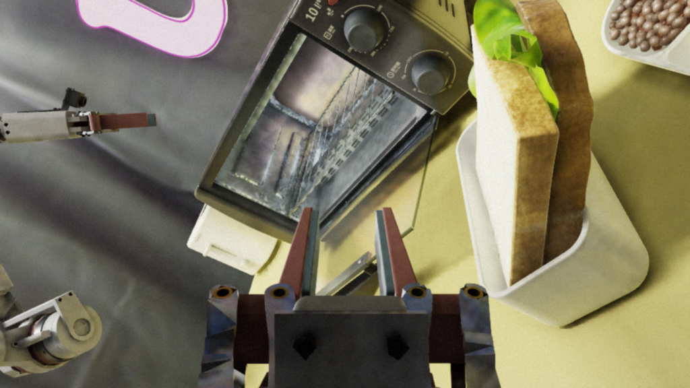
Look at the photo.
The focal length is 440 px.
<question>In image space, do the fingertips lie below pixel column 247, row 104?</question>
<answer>Yes</answer>
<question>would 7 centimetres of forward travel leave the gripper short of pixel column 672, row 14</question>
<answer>Yes</answer>
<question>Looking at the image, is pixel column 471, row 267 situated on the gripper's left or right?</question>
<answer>right</answer>
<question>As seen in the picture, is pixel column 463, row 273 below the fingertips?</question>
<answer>Yes</answer>
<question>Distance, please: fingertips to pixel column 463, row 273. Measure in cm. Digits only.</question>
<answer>18</answer>
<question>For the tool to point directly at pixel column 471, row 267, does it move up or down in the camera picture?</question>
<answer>down</answer>
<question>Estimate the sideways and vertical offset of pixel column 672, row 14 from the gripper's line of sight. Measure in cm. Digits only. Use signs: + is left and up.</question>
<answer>-19, +9</answer>
